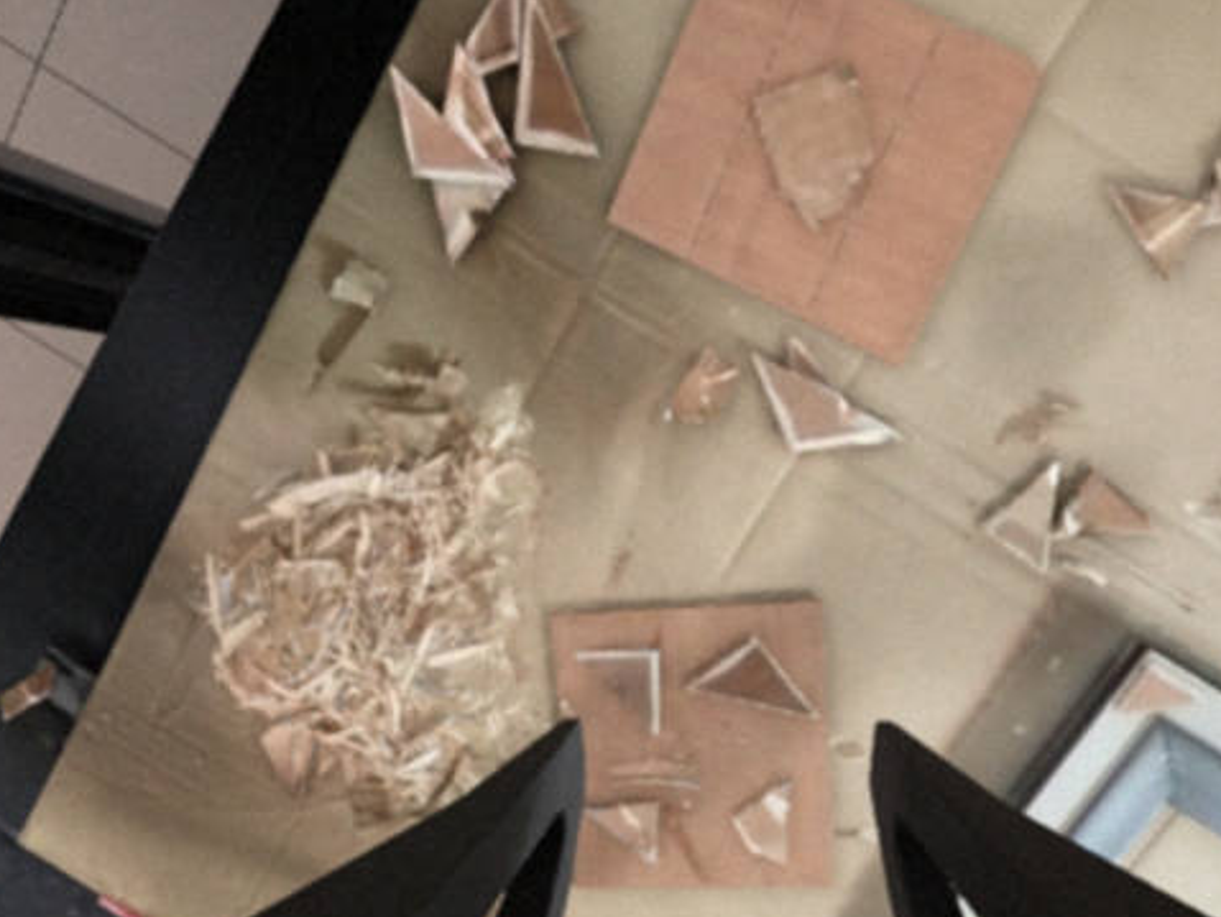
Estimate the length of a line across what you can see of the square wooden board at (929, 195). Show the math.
True size ~ 4.4 cm
Endpoints: (876, 170), (973, 216)
Apparent size = sqrt((973 - 876)**2 + (216 - 170)**2) = 107 px
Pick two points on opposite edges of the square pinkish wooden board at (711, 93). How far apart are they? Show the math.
True size ~ 3.7 cm
Endpoints: (664, 74), (750, 109)
Apparent size = sqrt((750 - 664)**2 + (109 - 74)**2) = 93 px
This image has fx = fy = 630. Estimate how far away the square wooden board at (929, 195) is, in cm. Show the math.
Depth = focal length * true size / apparent size = 630 * 4.4 / 107 = 25.9 cm
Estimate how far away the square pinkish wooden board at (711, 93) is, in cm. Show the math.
Depth = focal length * true size / apparent size = 630 * 3.7 / 93 = 25.1 cm
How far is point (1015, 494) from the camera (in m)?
0.275
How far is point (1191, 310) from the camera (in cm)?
26.1
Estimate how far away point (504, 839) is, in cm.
7.4
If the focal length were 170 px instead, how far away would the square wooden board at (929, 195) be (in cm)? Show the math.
Depth = focal length * true size / apparent size = 170 * 4.4 / 107 = 7.0 cm
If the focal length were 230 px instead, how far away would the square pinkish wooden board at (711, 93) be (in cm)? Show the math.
Depth = focal length * true size / apparent size = 230 * 3.7 / 93 = 9.2 cm
